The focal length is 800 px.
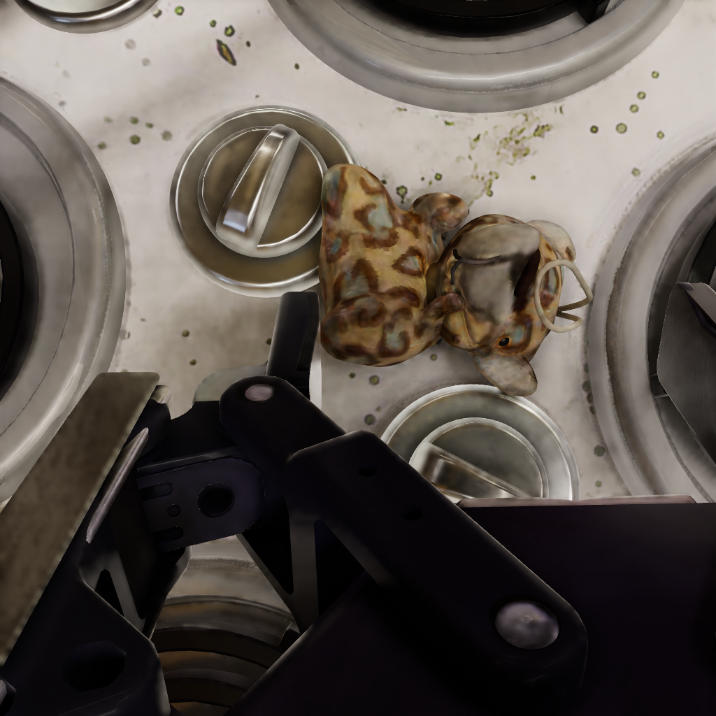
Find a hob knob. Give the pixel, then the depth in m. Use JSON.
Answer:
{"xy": [278, 212], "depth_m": 0.208}

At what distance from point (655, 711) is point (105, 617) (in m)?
0.05

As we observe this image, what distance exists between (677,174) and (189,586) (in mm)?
162

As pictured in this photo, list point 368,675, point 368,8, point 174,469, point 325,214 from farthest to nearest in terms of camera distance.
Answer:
point 368,8 → point 325,214 → point 174,469 → point 368,675

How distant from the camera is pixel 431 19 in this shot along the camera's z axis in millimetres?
210

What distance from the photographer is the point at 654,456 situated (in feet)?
0.64

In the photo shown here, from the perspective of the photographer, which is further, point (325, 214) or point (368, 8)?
point (368, 8)

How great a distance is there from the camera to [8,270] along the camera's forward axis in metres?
0.20

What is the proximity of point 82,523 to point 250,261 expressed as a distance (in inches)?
5.06

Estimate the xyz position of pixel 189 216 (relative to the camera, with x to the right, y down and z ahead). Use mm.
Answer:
(-45, -38, 215)

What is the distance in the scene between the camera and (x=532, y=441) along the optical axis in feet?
0.66

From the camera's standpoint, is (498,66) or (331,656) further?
(498,66)

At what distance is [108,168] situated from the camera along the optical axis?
0.22m

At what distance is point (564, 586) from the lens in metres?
0.09

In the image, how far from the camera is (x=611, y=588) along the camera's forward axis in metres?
0.09

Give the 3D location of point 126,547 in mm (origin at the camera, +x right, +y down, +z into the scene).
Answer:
(-31, 25, 107)

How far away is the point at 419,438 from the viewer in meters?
0.20
